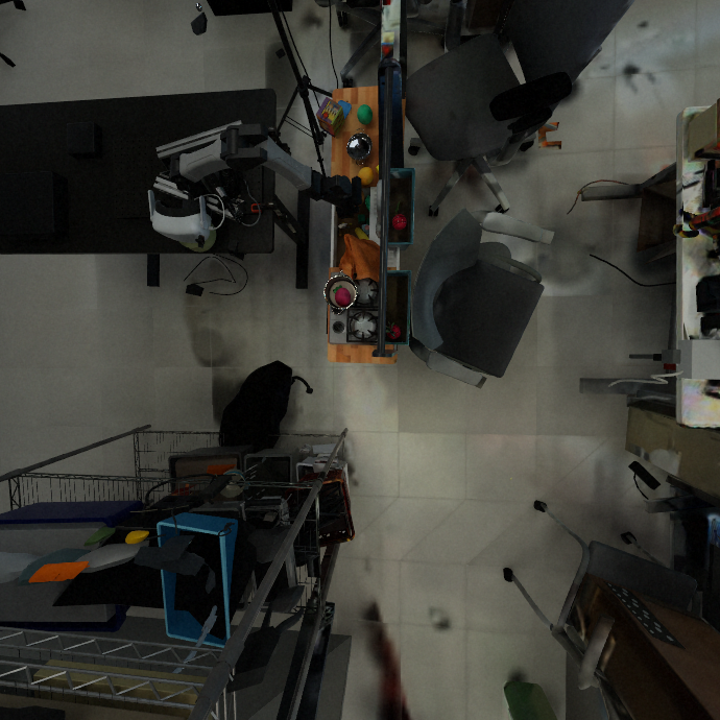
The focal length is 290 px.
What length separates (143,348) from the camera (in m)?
1.945

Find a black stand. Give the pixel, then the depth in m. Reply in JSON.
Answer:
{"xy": [301, 85], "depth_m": 1.309}

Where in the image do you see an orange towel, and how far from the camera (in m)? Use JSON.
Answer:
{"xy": [365, 263], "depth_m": 1.077}

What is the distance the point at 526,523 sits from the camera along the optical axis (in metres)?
1.731

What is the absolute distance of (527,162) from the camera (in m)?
1.623

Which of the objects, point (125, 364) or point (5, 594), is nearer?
point (5, 594)

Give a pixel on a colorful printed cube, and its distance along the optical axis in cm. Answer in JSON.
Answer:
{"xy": [328, 121], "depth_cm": 109.7}

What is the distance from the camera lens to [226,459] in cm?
158.4

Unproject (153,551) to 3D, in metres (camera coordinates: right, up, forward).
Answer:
(-0.618, -0.576, 0.896)

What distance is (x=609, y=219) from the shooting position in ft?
5.225

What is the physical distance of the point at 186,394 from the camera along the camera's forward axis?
1.928m

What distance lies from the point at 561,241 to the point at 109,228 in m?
2.205

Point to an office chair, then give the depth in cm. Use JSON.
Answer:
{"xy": [473, 77], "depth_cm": 119.5}

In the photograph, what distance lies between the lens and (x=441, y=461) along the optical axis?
1.766 metres

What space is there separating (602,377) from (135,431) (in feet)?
9.217

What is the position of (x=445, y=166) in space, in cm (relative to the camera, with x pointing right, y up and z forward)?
(50.0, 113.3, 167.4)

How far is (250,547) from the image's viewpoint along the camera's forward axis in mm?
980

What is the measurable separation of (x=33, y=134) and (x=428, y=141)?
1.623m

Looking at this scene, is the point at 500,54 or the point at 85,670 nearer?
the point at 85,670

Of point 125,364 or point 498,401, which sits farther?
point 125,364

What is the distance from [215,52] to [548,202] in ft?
7.339
